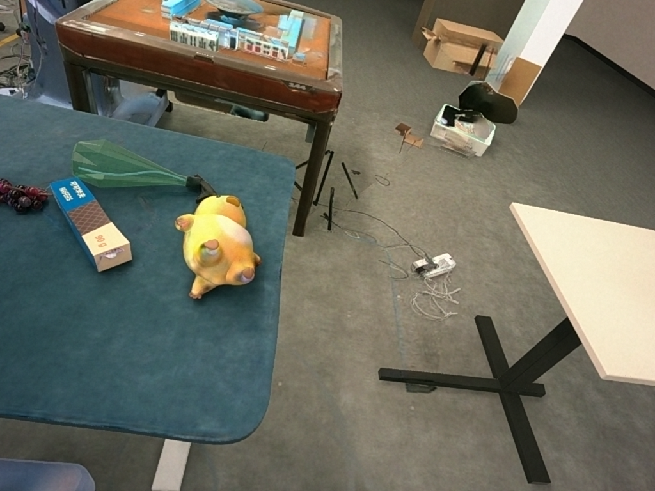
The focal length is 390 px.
From the lens, the green spray bottle at (89, 159) is about 729 mm away.
The real-world distance between the yellow toy at (213, 259) and the point at (219, 144) is approximately 503 mm.
Comparing how far the dark red grapes at (22, 192) and the yellow toy at (213, 259) are from the camera, the farther is the dark red grapes.
In camera coordinates, the point at (73, 286) has a depth of 612 mm.
The camera depth at the wafer box at (96, 239) is 635 mm.
In the real scene, the wafer box at (96, 239) and the dark red grapes at (22, 192) are separated by 195 mm, point to point.
As for the point at (565, 215) and the point at (219, 144), the farther away is the point at (565, 215).
